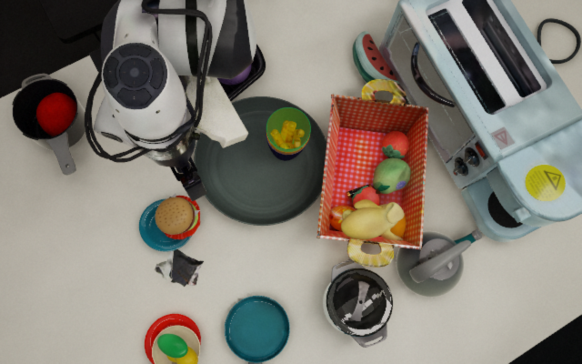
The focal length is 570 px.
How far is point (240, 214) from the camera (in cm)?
106.2
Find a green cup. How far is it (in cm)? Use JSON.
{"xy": [275, 119], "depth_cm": 102.0}
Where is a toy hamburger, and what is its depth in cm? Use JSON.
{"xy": [183, 224], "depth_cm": 99.1}
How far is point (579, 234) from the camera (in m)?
1.096
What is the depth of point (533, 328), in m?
1.045
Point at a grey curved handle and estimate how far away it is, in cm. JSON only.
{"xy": [420, 272], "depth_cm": 95.8}
